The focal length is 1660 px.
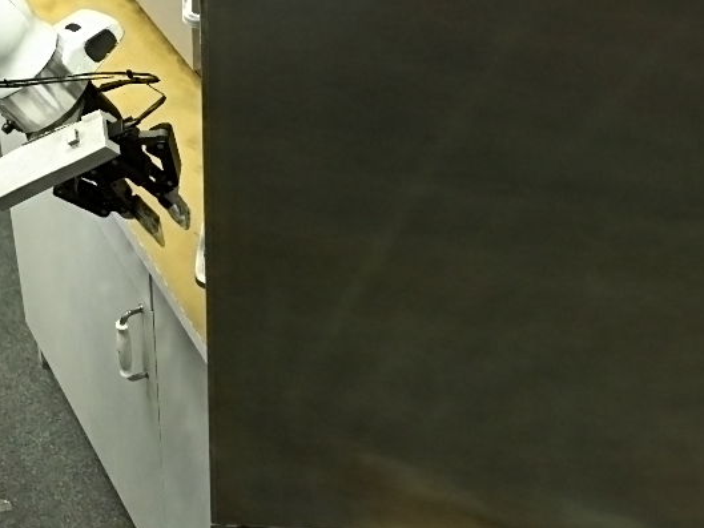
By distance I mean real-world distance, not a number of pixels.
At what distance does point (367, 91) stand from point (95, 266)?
112.1 centimetres

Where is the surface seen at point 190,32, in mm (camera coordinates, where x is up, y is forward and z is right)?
(286, 2030, -199)

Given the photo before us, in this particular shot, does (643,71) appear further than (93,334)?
No

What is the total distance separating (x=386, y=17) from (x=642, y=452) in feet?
1.76

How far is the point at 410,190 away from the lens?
4.197ft

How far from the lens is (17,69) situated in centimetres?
141.5

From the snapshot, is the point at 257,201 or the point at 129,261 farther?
the point at 129,261

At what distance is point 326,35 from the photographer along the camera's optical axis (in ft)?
3.85

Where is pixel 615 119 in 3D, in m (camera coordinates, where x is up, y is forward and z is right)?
(0.106, 1.221, 0.193)

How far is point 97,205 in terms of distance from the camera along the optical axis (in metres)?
1.57

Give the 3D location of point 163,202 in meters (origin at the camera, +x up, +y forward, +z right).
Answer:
(0.058, 1.562, -0.179)

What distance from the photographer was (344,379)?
4.739 ft

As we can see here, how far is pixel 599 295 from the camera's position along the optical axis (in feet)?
4.45

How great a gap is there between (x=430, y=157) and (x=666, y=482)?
0.45 m

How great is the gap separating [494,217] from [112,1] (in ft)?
3.56

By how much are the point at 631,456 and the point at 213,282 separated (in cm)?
42.2

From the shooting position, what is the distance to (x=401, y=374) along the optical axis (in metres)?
1.44

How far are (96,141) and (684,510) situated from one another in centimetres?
64.2

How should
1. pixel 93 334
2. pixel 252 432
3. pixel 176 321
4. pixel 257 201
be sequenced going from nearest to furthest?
pixel 257 201 < pixel 252 432 < pixel 176 321 < pixel 93 334

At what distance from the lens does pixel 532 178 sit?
126.6 centimetres

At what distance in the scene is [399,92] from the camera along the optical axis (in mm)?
1209

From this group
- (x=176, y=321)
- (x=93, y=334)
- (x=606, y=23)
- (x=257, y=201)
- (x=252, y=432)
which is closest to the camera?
(x=606, y=23)

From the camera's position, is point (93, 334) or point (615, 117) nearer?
point (615, 117)
